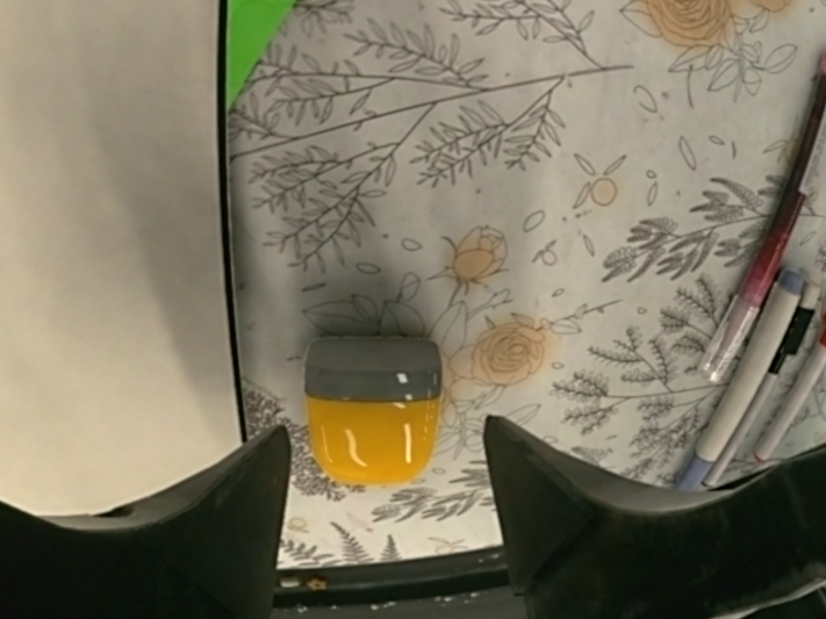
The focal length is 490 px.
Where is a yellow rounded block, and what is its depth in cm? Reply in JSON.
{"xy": [344, 427], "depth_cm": 15.4}
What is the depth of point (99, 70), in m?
0.12
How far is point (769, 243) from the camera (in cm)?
13.9
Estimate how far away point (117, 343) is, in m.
0.15
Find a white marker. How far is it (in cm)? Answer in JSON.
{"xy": [780, 422], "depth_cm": 17.8}
